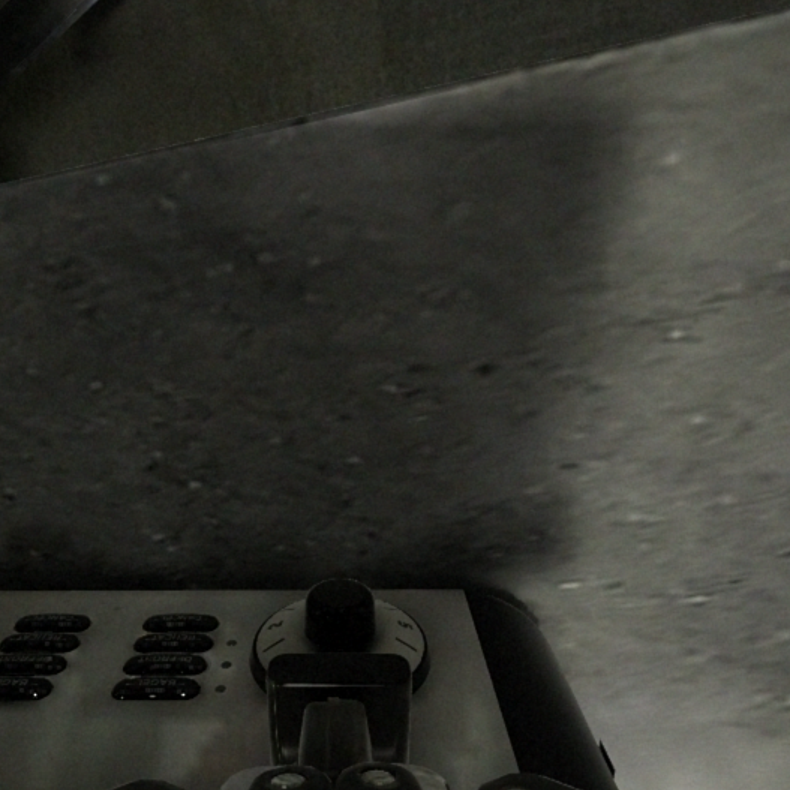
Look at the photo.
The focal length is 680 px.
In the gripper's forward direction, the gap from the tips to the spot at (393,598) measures 0.08 m.
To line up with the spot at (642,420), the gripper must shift right.
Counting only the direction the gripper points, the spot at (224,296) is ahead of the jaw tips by 0.07 m.
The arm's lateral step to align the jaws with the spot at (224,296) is 0.03 m to the left.
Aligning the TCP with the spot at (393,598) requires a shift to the right.
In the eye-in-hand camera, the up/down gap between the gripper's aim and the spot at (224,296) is 0.11 m up.
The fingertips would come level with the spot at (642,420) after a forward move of 0.08 m.
